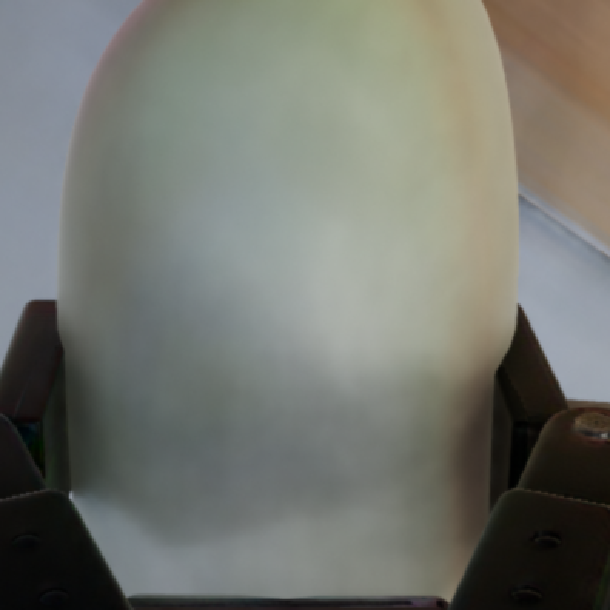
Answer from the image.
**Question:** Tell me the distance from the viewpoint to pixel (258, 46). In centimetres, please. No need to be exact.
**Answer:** About 15 centimetres.

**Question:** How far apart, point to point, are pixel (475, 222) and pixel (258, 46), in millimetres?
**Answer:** About 32 millimetres.

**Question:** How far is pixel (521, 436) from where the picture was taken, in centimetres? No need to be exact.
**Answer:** About 16 centimetres.

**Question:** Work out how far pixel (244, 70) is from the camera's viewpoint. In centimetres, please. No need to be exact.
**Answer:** About 15 centimetres.

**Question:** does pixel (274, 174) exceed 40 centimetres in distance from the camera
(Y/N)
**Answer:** N.

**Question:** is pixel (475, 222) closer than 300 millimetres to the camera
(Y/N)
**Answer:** Y.

